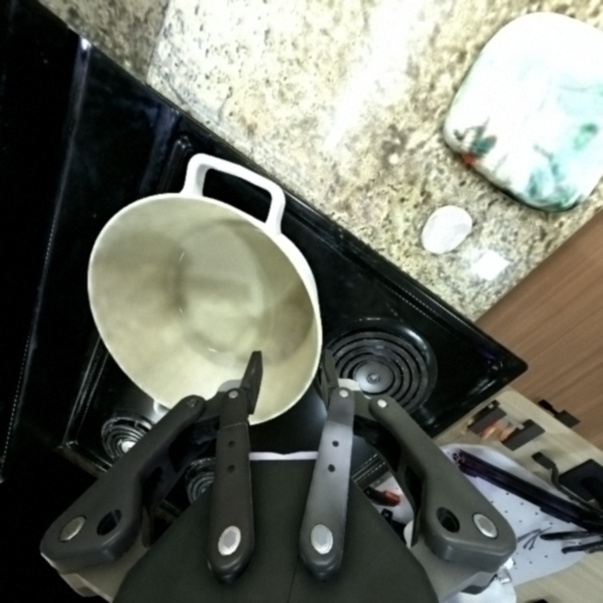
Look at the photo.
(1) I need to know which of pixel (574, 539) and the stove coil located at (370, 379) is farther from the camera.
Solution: Pixel (574, 539)
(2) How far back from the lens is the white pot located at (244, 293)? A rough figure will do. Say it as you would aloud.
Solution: Thirty centimetres
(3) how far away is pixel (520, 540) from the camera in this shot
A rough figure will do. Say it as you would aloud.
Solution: Forty-nine centimetres
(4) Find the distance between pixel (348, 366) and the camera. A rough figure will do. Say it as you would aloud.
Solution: Thirty-one centimetres
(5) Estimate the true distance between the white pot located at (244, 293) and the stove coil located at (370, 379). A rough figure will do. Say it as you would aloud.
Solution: Twenty-three centimetres
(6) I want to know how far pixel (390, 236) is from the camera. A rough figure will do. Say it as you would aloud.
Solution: Thirty-one centimetres
